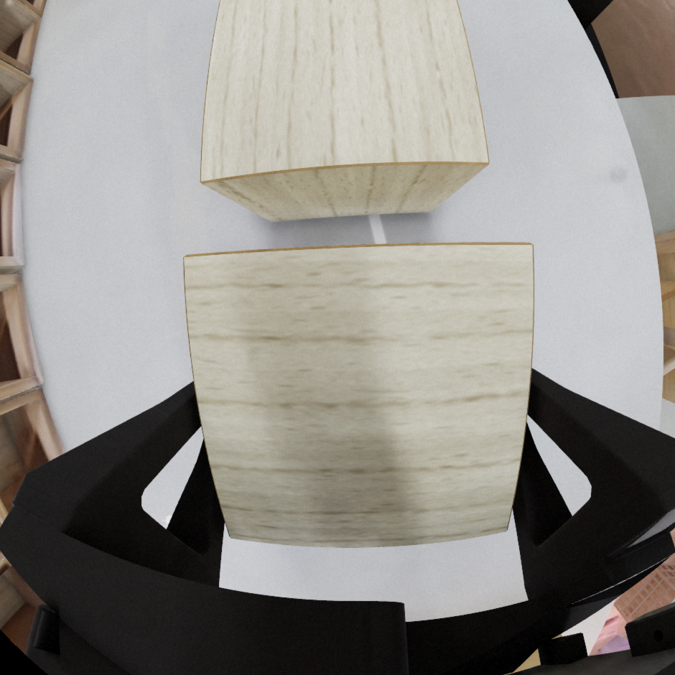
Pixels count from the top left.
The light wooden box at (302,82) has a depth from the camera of 8 cm.
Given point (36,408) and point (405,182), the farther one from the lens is point (36,408).
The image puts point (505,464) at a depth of 8 cm.
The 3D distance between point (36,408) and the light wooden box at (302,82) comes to 30 cm.
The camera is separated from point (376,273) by 7 cm.
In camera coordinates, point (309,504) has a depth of 9 cm.
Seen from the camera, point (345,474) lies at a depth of 8 cm.
